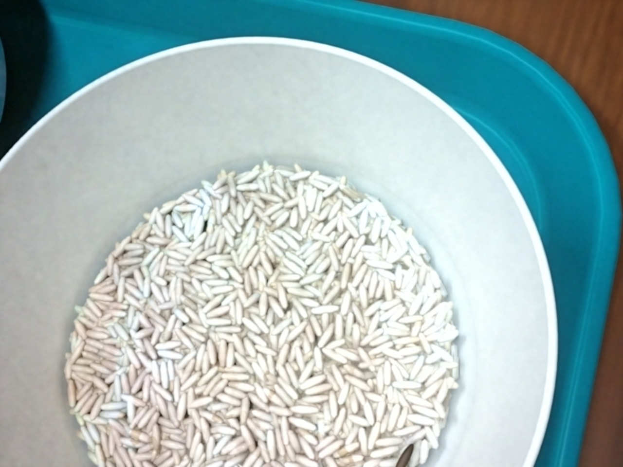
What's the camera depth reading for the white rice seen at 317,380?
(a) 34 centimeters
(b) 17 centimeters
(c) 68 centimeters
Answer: b
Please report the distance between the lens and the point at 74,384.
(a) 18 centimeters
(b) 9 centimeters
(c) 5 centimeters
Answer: a
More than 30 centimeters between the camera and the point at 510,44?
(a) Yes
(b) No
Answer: b
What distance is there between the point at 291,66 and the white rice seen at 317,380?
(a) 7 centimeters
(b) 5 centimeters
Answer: a
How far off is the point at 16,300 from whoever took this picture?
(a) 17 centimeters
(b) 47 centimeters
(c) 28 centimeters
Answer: a
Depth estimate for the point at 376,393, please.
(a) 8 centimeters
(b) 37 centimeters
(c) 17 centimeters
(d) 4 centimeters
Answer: c
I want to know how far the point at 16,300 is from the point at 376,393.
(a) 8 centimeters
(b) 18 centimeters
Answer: a
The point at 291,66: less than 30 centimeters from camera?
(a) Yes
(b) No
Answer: a
